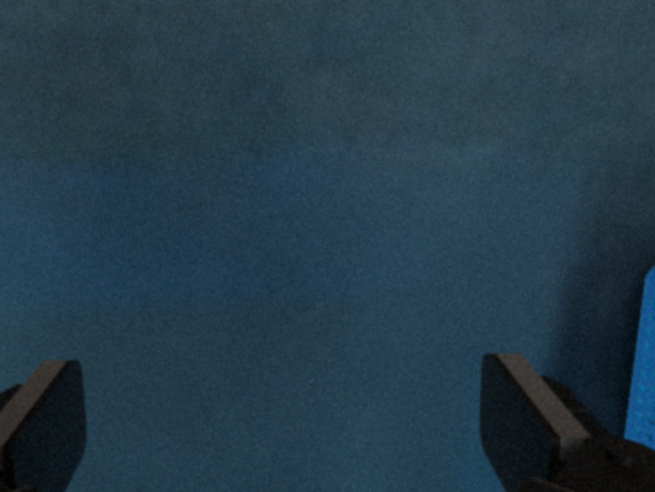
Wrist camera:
<question>How far from pixel (365, 28) is pixel (566, 356)? Report lengths in cm.</question>
<answer>20.3 centimeters</answer>
<question>Camera-to-pixel (61, 413) range? Report lengths in cm.</question>
<answer>13.1 centimeters</answer>
<question>How far does pixel (463, 431) sit from pixel (61, 413)? Report lengths in cm.</question>
<answer>28.9 centimeters</answer>
